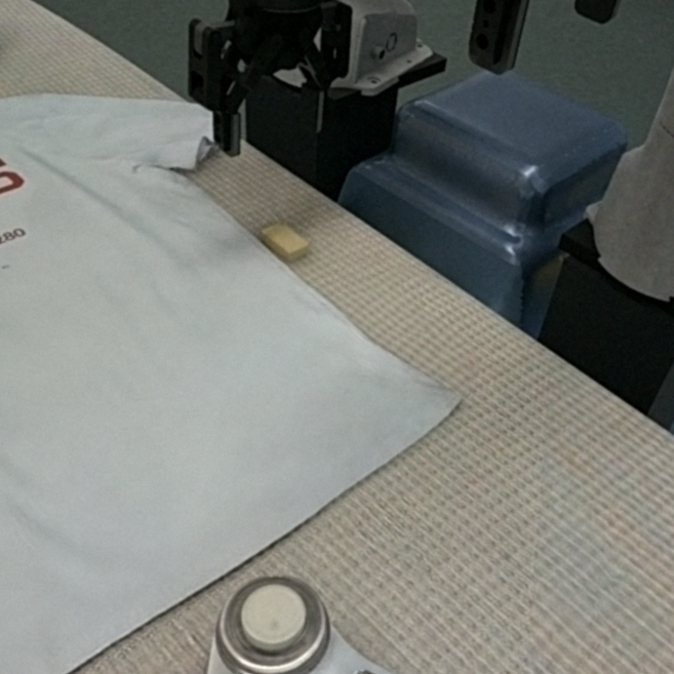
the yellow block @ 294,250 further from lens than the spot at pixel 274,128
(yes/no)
no

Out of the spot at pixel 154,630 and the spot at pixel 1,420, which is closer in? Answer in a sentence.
In this photo, of the spot at pixel 154,630 and the spot at pixel 1,420, the one closer to the camera is the spot at pixel 154,630.

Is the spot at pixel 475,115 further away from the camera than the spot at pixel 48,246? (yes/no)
yes

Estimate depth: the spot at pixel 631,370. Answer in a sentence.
The estimated depth of the spot at pixel 631,370 from the camera is 78 cm.

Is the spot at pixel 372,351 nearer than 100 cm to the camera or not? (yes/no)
yes

